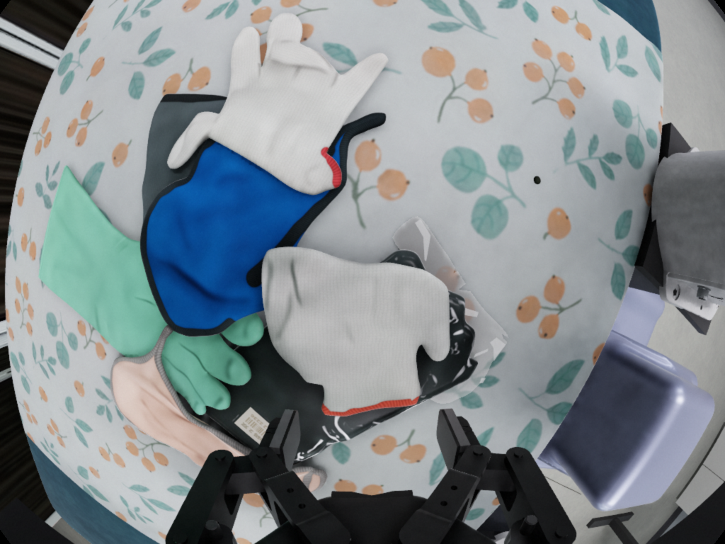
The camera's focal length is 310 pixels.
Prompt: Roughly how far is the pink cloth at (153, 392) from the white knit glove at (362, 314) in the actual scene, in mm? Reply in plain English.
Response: About 205 mm apart.

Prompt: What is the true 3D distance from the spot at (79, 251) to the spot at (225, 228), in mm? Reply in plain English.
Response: ~175 mm

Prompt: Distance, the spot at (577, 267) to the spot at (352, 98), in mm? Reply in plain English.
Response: About 216 mm apart.

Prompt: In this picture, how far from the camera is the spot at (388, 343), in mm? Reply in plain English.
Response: Roughly 190 mm.

